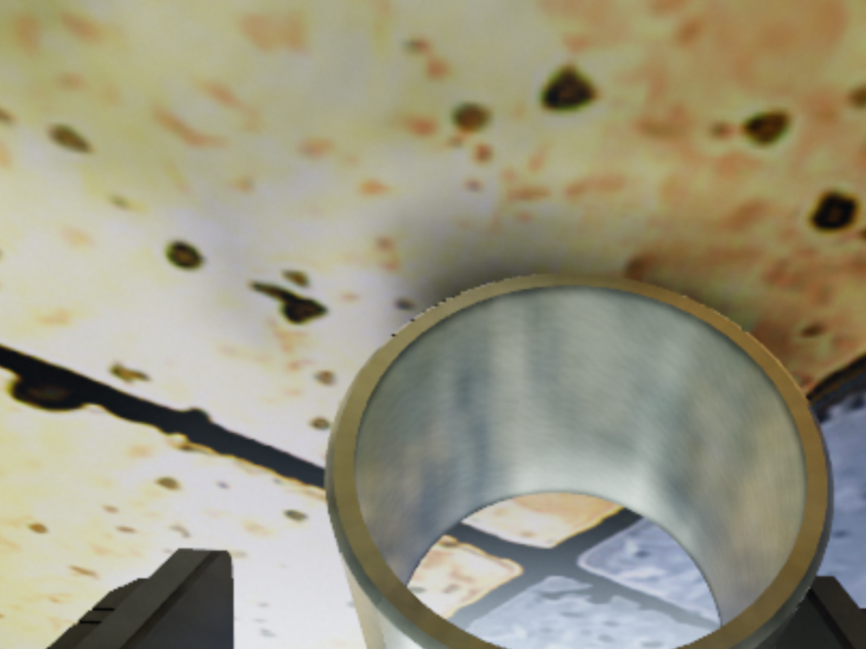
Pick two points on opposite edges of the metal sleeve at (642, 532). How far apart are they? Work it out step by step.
Actual size ~ 6.3 cm
Opposite edges: (339, 550), (831, 522)
Size in the image = sqrt((831 - 339)**2 + (550 - 522)**2) = 493 px
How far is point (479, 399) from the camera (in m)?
0.16
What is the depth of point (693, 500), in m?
0.17
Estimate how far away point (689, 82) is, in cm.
12.1
